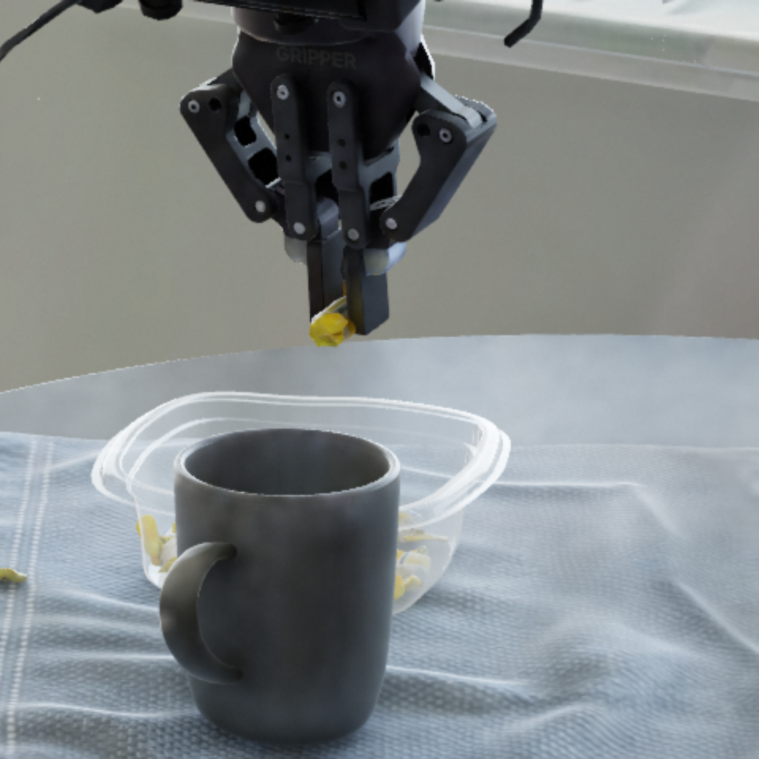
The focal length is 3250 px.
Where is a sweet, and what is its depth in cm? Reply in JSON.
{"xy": [339, 328], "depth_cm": 126.8}
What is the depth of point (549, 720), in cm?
128.3
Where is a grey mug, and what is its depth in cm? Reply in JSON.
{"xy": [260, 593], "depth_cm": 123.9}
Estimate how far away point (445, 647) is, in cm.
137.1
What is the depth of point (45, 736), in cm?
126.5
